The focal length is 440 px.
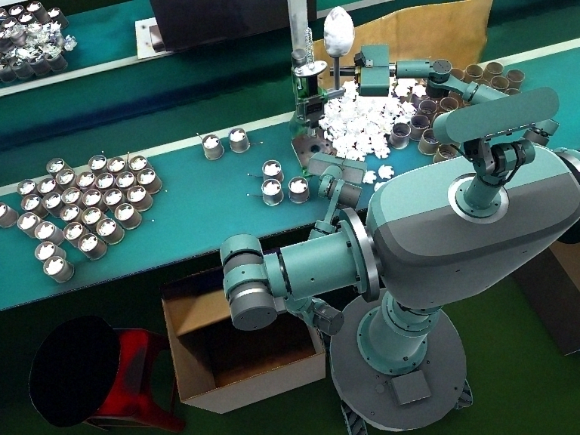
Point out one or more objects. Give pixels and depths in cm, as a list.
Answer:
- white egg-shaped knob [338,46]: 106.6 cm
- dark seat cushion [75,372]: 142.0 cm
- grey metal can [398,144]: 137.7 cm
- red plastic stool [133,390]: 142.4 cm

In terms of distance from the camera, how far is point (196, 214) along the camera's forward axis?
134.2 cm

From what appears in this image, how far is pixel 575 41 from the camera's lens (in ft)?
5.085

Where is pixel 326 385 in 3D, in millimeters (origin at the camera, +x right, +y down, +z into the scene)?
(150, 687, 1794)

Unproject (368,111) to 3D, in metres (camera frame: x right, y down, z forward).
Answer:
(0.261, -0.351, 1.452)

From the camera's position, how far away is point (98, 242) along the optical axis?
1.262m

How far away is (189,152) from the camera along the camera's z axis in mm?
1452

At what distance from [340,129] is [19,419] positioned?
5.761ft

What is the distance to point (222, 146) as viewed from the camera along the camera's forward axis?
4.740 feet

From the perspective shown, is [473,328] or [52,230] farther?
[473,328]

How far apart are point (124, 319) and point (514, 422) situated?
5.485ft

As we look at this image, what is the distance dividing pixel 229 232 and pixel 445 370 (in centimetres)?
90.4

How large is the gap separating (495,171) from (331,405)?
1428mm

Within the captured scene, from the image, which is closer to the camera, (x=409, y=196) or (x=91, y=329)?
(x=409, y=196)

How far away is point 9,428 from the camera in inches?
71.15

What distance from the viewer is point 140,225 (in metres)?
1.339

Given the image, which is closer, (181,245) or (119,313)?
(181,245)

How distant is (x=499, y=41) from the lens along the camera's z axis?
158.1 cm
